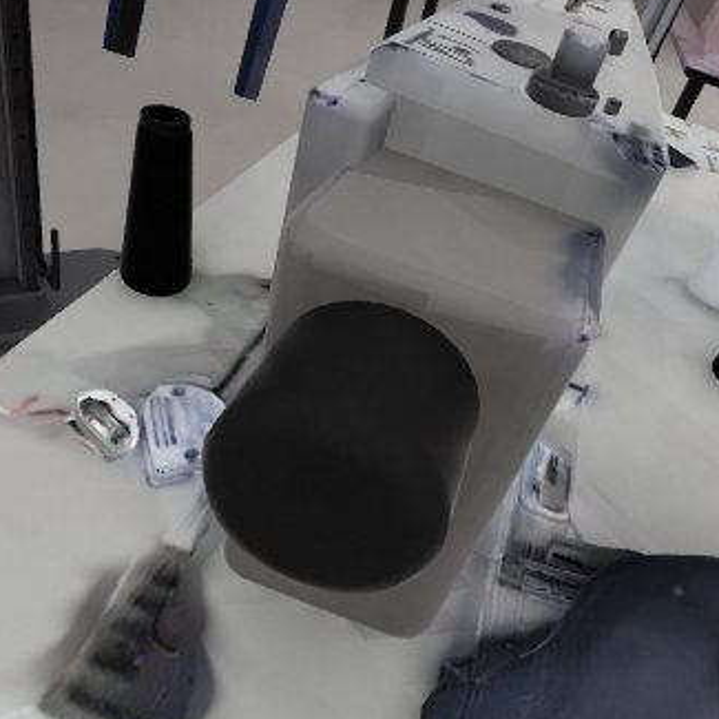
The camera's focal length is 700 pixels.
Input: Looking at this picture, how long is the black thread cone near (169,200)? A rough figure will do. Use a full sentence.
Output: The true length of the black thread cone near (169,200), not its pixel size, is 12 centimeters.
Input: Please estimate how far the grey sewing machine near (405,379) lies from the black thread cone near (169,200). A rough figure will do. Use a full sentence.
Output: distance from the grey sewing machine near (405,379) to the black thread cone near (169,200) is roughly 28 centimeters
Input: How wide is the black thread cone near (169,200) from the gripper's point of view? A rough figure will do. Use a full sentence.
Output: From the image, the width of the black thread cone near (169,200) is estimated at 4 centimeters.
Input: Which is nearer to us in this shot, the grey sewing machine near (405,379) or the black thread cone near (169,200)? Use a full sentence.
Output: Measured from the camera, the closer of the grey sewing machine near (405,379) and the black thread cone near (169,200) is the grey sewing machine.
